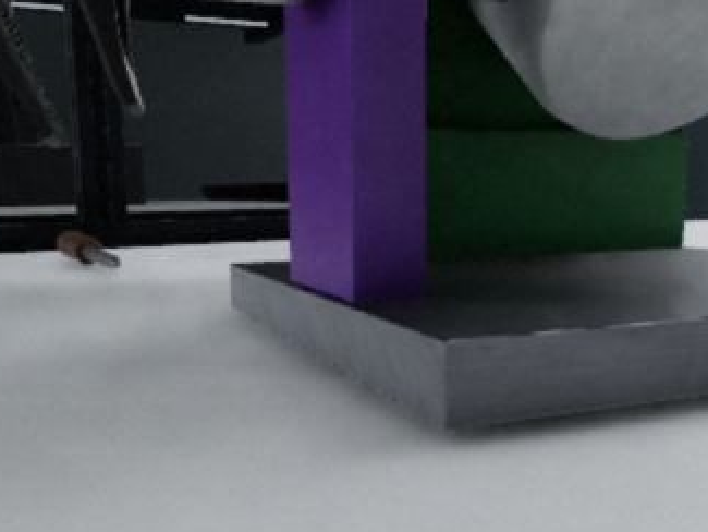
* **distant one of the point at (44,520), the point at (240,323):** the point at (240,323)
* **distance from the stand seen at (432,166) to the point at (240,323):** 7 cm
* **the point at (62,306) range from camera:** 24 cm
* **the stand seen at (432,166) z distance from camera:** 22 cm
